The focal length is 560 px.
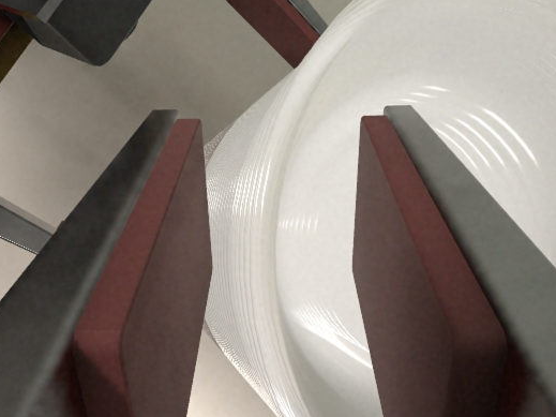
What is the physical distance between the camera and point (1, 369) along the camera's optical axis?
3.0cm

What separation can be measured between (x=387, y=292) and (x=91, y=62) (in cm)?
7.7

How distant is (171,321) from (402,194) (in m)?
0.02

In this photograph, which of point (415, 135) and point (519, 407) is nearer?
point (519, 407)

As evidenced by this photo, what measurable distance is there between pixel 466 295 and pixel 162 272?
0.92 inches

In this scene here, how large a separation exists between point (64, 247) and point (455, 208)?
1.21 inches

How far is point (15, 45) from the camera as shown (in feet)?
0.43

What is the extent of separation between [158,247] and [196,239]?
2.1 centimetres

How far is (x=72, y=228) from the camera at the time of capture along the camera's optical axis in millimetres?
43

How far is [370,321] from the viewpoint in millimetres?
64

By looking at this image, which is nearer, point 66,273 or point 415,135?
point 66,273

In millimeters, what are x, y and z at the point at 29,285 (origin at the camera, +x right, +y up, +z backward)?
(-17, -5, -37)

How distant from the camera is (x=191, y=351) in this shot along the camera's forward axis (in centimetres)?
6.0

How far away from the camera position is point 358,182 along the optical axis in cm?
7.2

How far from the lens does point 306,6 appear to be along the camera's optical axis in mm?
167

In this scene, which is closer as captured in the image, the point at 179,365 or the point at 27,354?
the point at 27,354

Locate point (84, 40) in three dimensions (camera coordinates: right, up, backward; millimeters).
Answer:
(-35, 31, -99)

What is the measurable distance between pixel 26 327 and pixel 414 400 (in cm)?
2.9

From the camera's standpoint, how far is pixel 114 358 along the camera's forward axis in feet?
0.11

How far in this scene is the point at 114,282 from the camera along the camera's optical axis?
0.125 feet

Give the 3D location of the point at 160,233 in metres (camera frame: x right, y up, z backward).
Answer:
(-0.010, -0.002, -0.045)
